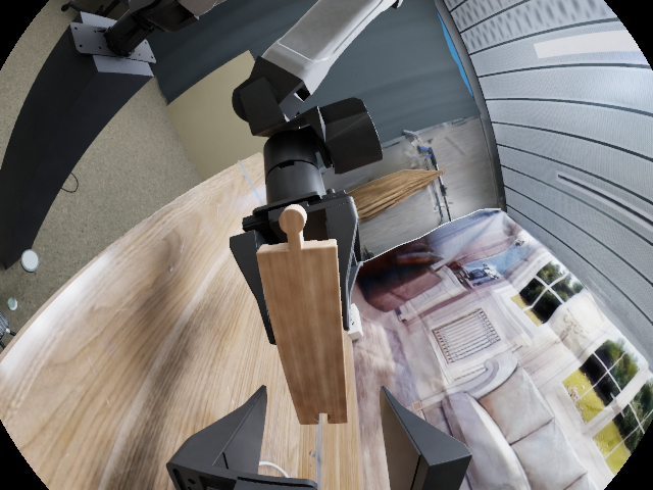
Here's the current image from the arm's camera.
The distance between the lens and the flat wooden board at (306, 331) is 134 mm.
Of the surface at (356, 162) and the surface at (258, 169), the lower depth value goes to the surface at (356, 162).
Looking through the camera, the surface at (309, 35) is about 194 mm away.
